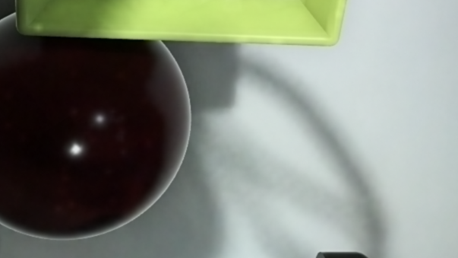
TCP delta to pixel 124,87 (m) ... right by 0.015, up by 0.015, forward by 0.029
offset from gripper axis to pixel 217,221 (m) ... right by 0.041, down by 0.046
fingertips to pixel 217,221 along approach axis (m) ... 0.072
